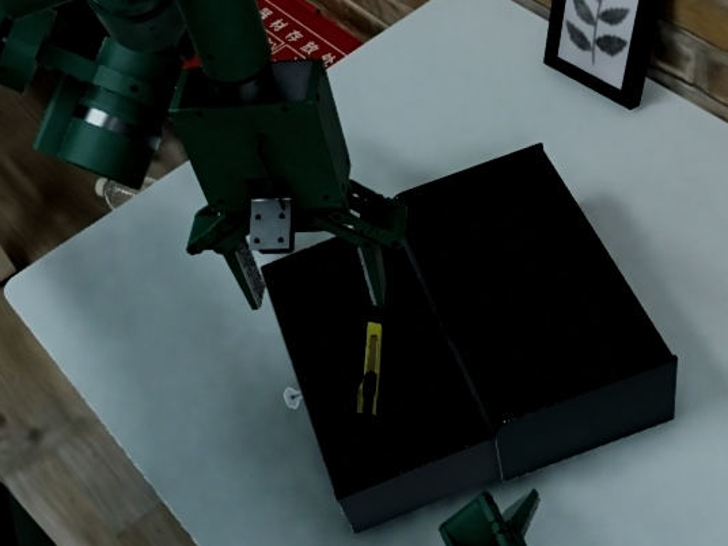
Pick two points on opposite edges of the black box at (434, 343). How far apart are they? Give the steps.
True span: about 28.2 cm
Endpoints: (285, 399), (621, 274)
Apparent span = sqrt((621 - 285)^2 + (399 - 274)^2) = 358 px
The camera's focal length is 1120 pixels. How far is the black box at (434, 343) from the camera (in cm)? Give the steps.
Depth = focal length * true span / apparent span = 1120 * 28.2 / 358 = 88.2 cm
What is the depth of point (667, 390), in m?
0.823
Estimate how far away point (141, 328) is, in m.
1.018
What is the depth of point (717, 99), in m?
1.035
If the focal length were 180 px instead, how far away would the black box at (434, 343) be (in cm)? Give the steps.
Depth = focal length * true span / apparent span = 180 * 28.2 / 358 = 14.2 cm
